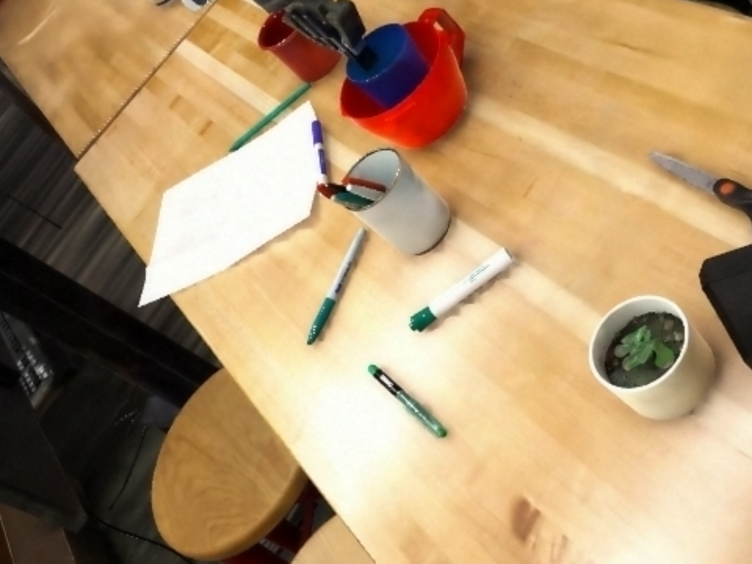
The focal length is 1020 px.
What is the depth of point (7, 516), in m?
2.573
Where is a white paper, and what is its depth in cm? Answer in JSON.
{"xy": [287, 176], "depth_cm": 128.1}
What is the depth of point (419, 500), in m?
0.877
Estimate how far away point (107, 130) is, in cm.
169.1
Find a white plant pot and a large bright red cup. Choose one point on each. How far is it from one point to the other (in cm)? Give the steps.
White plant pot: at (647, 351), depth ≈ 75.7 cm
Large bright red cup: at (433, 108), depth ≈ 108.9 cm
Gap in the image plane ≈ 26.8 cm
Depth gap = 108.9 - 75.7 = 33.2 cm
Total distance = sqrt(gap in the image plane^2 + depth gap^2) = sqrt(26.8^2 + 33.2^2) = 42.7 cm
